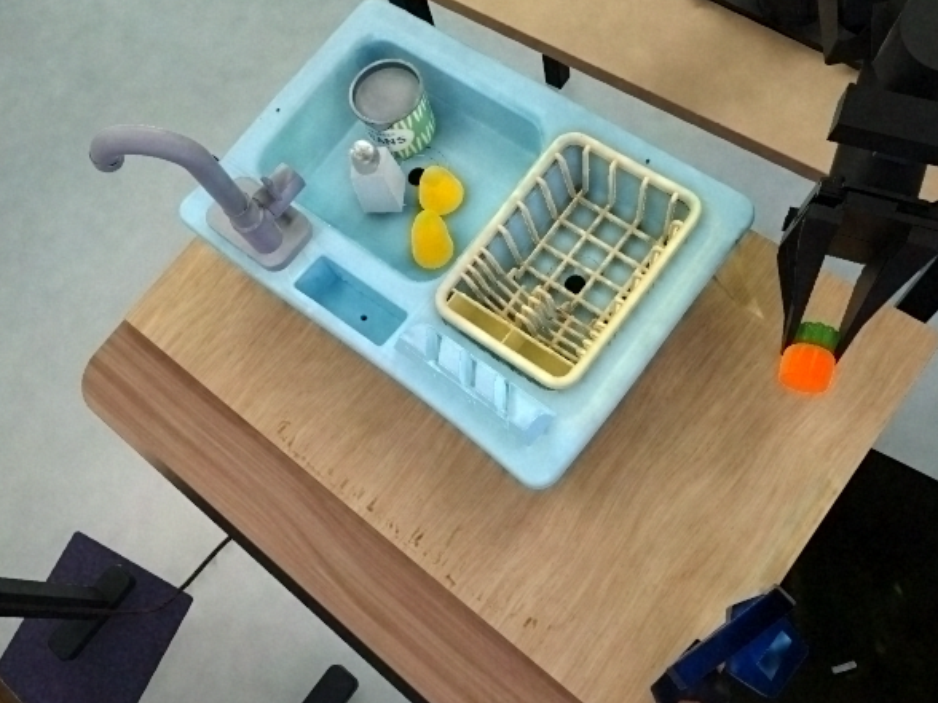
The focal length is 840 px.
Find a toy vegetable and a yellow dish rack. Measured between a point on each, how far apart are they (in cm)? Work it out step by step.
Toy vegetable: pixel (814, 357), depth ≈ 56.9 cm
Yellow dish rack: pixel (460, 310), depth ≈ 65.7 cm
Difference in the image plane ≈ 24.2 cm
Depth difference = 65.7 - 56.9 = 8.8 cm
Straight-line distance = √(difference in the image plane² + depth difference²) = √(24.2² + 8.8²) = 25.8 cm
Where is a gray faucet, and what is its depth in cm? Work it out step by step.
Location: (284, 176)
Edge pixels: (262, 205), (293, 169)
Size in pixels = √((293 - 262)² + (205 - 169)²) = 48 px
Actual size ≈ 3.6 cm
Distance from the camera = focal length × actual size / size in pixels = 840 × 3.6 / 48 = 63.0 cm
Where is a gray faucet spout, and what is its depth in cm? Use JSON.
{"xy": [115, 147], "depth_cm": 54.9}
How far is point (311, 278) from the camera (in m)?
0.687
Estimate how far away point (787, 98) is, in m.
0.797
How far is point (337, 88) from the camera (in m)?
0.750
